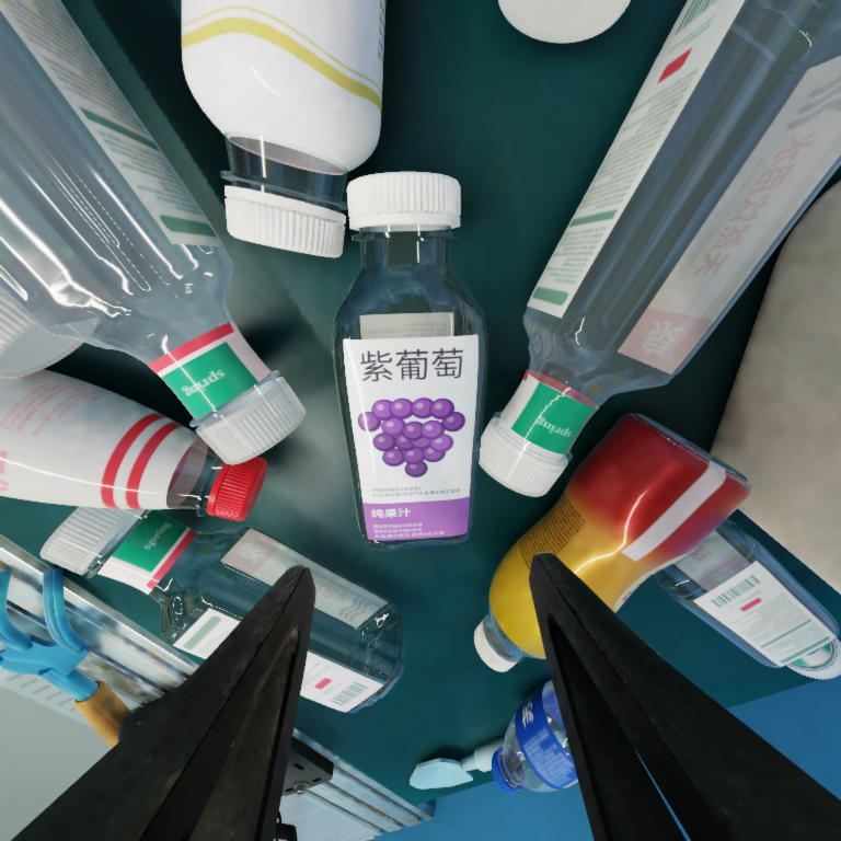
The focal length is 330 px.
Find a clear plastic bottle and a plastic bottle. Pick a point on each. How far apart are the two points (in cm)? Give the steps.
Clear plastic bottle: at (739, 174), depth ≈ 9.9 cm
Plastic bottle: at (414, 384), depth ≈ 11.7 cm
Offset across the image ≈ 11.4 cm
Depth offset = 11.7 − 9.9 = 1.8 cm
Straight-line distance = √(offset across the image² + depth offset²) = √(11.4² + 1.8²) = 11.5 cm
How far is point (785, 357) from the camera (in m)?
0.16
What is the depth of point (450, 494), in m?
0.14
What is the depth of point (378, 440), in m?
0.13
